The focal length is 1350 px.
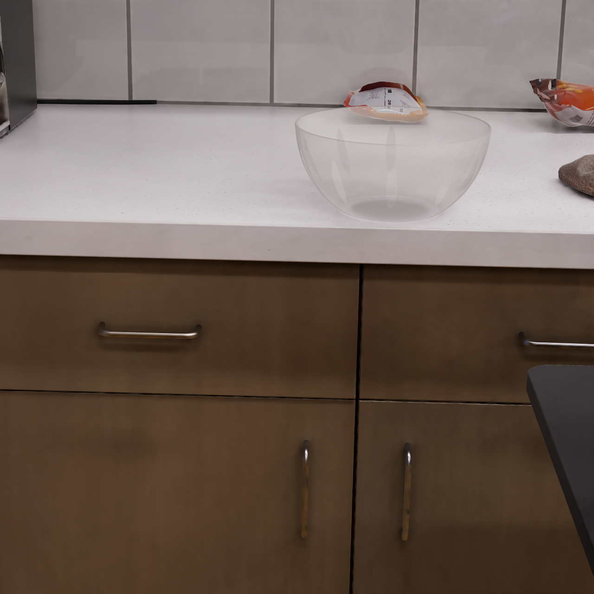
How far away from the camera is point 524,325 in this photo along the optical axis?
54.73 inches

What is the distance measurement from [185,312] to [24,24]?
0.586m

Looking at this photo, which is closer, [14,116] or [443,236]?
[443,236]

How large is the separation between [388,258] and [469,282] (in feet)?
0.316

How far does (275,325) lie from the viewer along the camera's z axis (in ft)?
4.586

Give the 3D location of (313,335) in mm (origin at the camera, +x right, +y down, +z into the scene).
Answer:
(17, 40, 1400)

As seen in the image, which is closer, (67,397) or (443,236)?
(443,236)

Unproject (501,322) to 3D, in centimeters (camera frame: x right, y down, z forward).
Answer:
(21.0, 2.6, 139.0)

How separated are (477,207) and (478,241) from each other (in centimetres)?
9.0

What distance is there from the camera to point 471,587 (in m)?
1.490

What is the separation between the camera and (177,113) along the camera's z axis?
6.126 feet

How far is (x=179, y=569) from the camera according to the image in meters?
1.495

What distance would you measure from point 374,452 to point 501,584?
213 mm

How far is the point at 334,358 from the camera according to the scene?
1.407 metres

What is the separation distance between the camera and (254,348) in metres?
1.407

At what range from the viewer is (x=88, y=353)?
1414 millimetres
